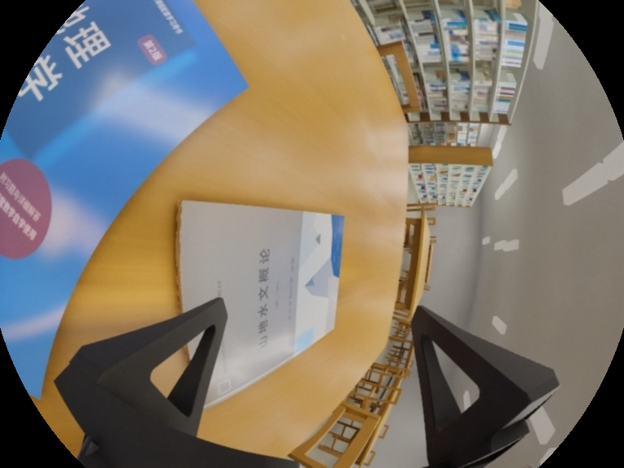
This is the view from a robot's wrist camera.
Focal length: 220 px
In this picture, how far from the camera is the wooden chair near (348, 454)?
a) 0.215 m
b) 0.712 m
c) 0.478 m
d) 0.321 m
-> c) 0.478 m
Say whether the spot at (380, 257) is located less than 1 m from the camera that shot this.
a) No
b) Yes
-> b) Yes
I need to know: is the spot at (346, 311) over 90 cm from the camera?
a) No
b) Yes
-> a) No
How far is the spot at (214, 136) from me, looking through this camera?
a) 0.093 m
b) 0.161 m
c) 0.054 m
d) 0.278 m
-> b) 0.161 m
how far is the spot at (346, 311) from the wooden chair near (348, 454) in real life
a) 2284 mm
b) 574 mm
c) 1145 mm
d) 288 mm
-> b) 574 mm
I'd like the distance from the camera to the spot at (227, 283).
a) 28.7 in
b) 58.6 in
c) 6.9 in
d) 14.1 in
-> c) 6.9 in
